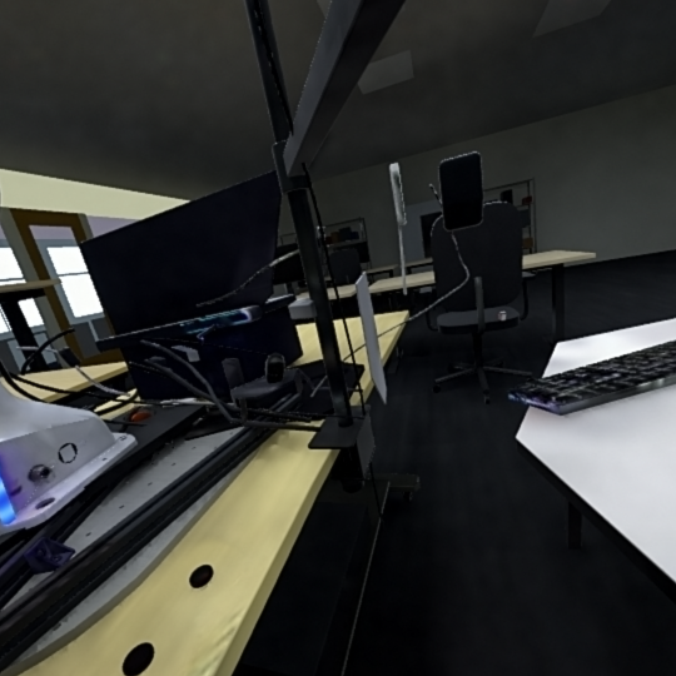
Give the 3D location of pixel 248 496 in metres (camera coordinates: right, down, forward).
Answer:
(-0.101, 0.183, 0.373)

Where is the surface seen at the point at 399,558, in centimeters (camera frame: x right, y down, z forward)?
(20.6, 74.5, 107.1)

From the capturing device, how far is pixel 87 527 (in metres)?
0.361

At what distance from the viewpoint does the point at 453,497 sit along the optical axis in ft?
4.241

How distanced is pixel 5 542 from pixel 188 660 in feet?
0.762

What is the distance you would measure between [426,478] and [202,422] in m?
1.166

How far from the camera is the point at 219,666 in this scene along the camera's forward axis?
8.26 inches

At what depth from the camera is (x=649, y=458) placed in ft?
1.409

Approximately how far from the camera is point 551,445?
0.496 meters

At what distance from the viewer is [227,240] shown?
1.934ft

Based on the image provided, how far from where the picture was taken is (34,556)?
303 mm

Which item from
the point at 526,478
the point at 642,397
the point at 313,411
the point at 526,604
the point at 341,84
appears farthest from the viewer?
the point at 526,478

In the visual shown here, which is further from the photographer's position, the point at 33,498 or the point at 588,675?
the point at 588,675

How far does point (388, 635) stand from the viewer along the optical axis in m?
0.852

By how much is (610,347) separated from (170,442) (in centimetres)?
98.8

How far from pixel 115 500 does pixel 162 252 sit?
0.427 meters

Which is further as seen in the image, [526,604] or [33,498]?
[526,604]
